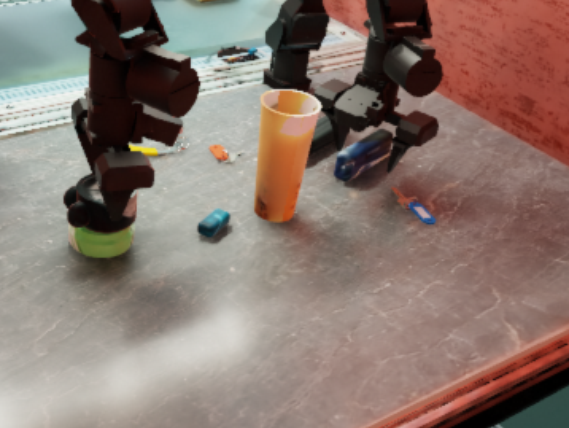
Q1. Give me the range from the camera to the blue stapler near (x=345, y=169). Round it.
A1. 51 inches

Q2. Give me the range from the camera to the tall cup near (x=280, y=166). Round it.
A2. 45 inches

Q3. Give me the range from the camera to the round tin near (x=85, y=242). Round it.
A3. 42 inches

Q4. Give me the range from the camera to pixel (x=369, y=118). Round it.
A4. 48 inches

